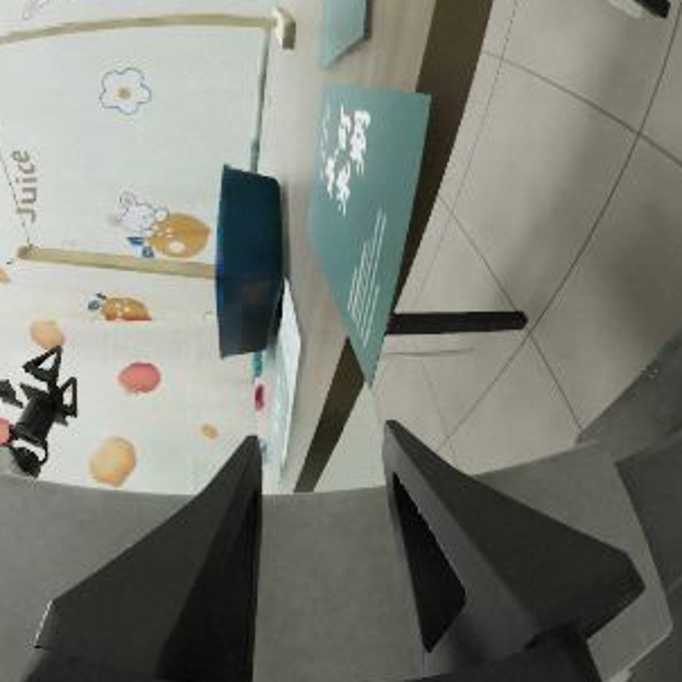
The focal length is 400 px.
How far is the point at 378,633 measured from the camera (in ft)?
0.458

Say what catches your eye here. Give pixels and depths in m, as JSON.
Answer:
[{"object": "wooden clothesline stand", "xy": [287, 32], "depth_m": 0.301}, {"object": "green postcard", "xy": [373, 188], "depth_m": 0.128}, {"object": "dark blue plastic tray", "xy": [251, 229], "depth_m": 0.352}]

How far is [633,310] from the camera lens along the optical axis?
2.313 ft

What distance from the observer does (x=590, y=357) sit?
83.5 cm

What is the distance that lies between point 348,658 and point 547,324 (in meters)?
1.019

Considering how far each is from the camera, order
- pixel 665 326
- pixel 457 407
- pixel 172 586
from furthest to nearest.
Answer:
1. pixel 457 407
2. pixel 665 326
3. pixel 172 586

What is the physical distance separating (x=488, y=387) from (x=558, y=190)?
2.100ft

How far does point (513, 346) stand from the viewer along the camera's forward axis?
1.124 metres

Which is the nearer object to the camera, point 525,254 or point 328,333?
point 328,333

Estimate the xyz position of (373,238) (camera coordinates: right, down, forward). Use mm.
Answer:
(11, -34, 131)

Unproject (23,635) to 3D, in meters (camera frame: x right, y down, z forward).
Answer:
(-0.119, 0.130, 0.097)

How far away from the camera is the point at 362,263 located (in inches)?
5.64

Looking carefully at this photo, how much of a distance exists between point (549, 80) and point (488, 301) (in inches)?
27.42

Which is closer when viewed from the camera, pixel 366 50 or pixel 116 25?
pixel 366 50

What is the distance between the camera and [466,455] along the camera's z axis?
1.367 metres

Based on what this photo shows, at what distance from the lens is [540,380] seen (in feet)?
3.313

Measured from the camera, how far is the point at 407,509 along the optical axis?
97mm

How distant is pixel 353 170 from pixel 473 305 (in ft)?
4.144
